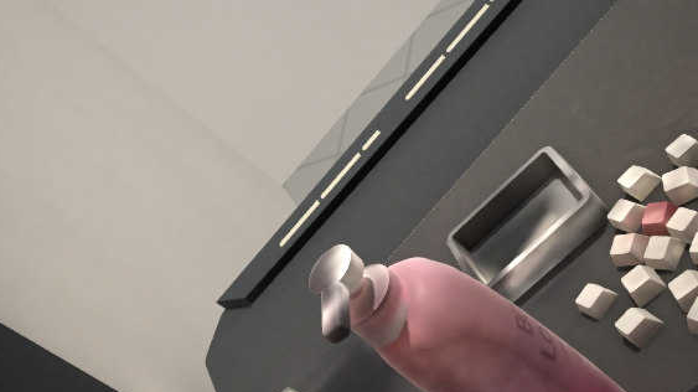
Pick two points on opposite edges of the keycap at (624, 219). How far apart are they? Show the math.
True size ≈ 1.8 cm
Edges: (621, 229), (631, 201)
Apparent size = sqrt((631 - 621)^2 + (229 - 201)^2) = 30 px
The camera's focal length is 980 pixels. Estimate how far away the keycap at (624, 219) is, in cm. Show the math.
Distance from the camera = focal length * true size / apparent size = 980 * 1.8 / 30 = 58.8 cm
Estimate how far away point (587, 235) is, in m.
0.606
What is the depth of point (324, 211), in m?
0.865
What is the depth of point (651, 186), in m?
0.588
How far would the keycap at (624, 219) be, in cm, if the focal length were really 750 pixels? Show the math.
Distance from the camera = focal length * true size / apparent size = 750 * 1.8 / 30 = 45.0 cm
